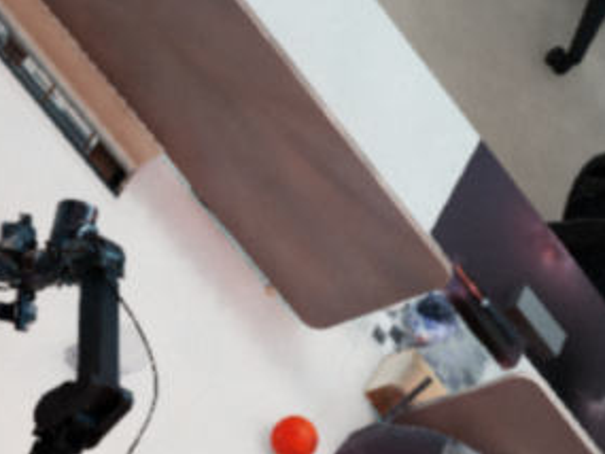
> Can you tell how far the black case at (x=504, y=351) is from the camera?
5.08 m
> Quick one: how much further out is the surface at (x=572, y=304) than the surface at (x=158, y=351)?
0.85 m
> I'd like the distance from the camera to the surface at (x=164, y=429).
4.44 m
> Please compute the straight-line distance between the black case at (x=504, y=351) and the surface at (x=158, y=351).
0.84 m
> How much distance lies between the surface at (x=398, y=431) and the surface at (x=115, y=128), point to point?
0.69 m
> How far back from the lens is the surface at (x=115, y=128)?
4.54 m
